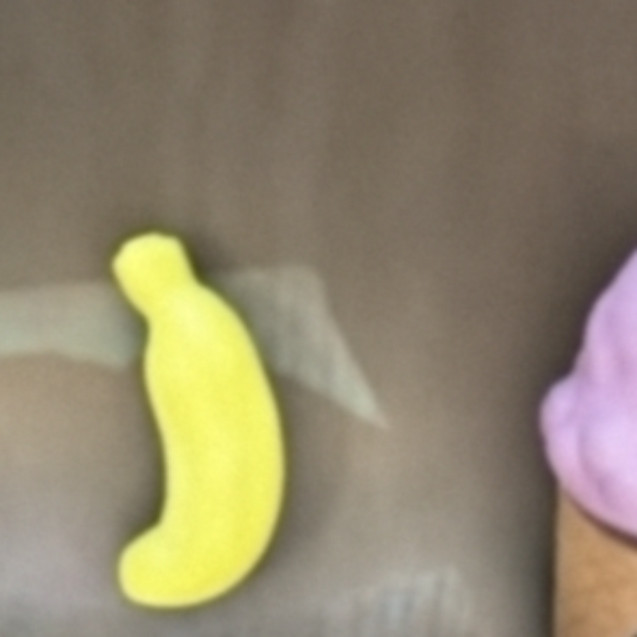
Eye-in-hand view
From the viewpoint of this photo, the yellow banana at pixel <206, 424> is 16.0 cm away.
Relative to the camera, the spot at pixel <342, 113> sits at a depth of 16.7 cm.
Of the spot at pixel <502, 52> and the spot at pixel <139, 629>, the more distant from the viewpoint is the spot at pixel <139, 629>.
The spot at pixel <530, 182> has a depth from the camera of 16.9 cm.
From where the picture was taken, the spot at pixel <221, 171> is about 17.0 cm away.
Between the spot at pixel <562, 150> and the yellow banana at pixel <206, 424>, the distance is 8.1 cm.
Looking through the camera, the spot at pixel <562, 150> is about 16.7 cm away.
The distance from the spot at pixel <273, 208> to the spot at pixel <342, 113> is 2.1 cm.
